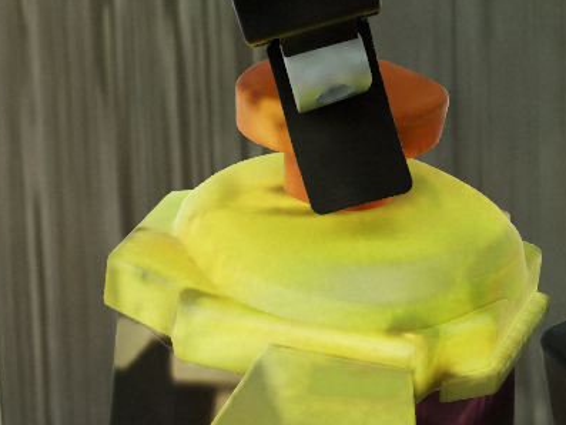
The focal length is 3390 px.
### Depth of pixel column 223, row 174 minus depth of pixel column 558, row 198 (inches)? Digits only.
-12.4

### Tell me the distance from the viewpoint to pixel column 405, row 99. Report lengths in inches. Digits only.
27.2

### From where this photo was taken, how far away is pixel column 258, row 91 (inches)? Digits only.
27.3

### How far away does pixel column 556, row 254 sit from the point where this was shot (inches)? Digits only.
40.9

